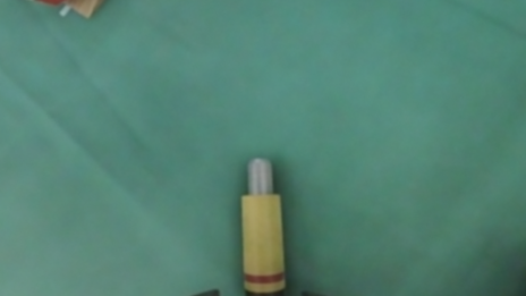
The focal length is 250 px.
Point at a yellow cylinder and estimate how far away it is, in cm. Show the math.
Position in the image: (268, 256)
Edge pixels: (243, 240), (282, 239)
Span in the image = √((282 - 243)² + (240 - 239)²) = 39 px
True span ≈ 2.1 cm
Distance = focal length · true span / span in the image = 250 · 2.1 / 39 = 13.5 cm
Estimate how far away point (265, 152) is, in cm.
16.6
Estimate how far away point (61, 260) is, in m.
0.169
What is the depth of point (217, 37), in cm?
18.7
